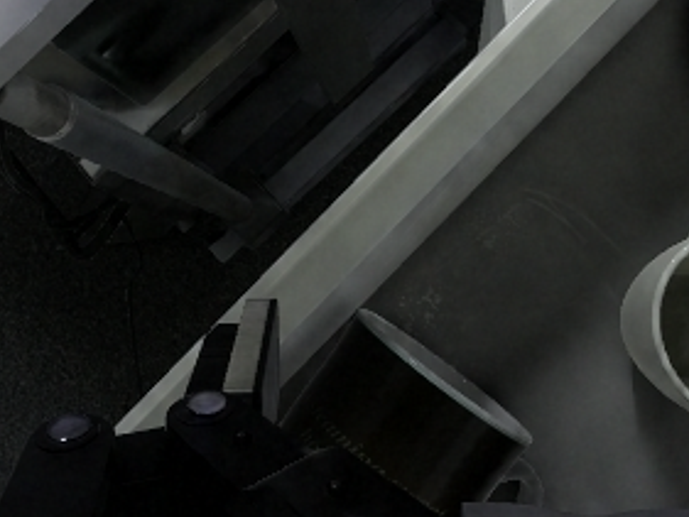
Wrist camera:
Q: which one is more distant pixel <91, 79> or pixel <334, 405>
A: pixel <91, 79>
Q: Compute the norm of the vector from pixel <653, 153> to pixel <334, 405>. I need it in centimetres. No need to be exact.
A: 20 cm
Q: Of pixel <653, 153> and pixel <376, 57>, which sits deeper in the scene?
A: pixel <376, 57>
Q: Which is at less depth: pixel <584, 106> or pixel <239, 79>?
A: pixel <584, 106>
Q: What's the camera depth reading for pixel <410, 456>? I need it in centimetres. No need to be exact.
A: 29 cm
